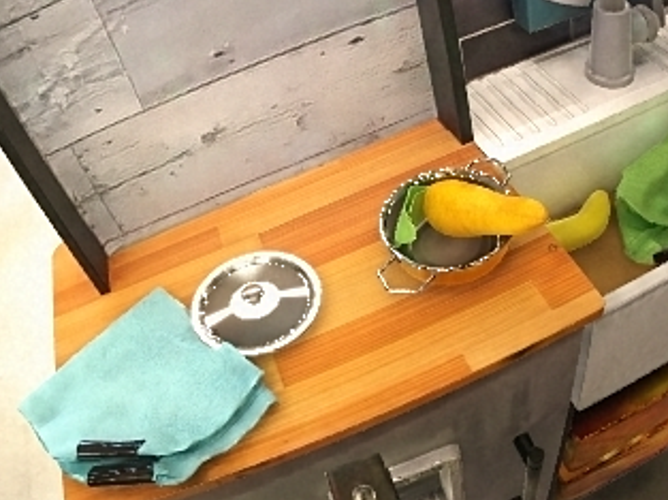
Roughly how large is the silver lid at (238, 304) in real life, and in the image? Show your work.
Physical size: about 9.8 cm
Opposite edges: (192, 304), (319, 304)
Size in pixels = 319 - 192 = 127 px
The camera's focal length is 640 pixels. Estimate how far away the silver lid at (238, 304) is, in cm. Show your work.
Distance from the camera = focal length * physical size / size in pixels = 640 * 9.8 / 127 = 49.4 cm
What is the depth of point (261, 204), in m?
0.558
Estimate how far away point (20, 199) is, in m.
1.772
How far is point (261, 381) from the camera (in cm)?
42.7
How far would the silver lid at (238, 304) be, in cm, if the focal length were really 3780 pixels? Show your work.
Distance from the camera = focal length * physical size / size in pixels = 3780 * 9.8 / 127 = 291.7 cm
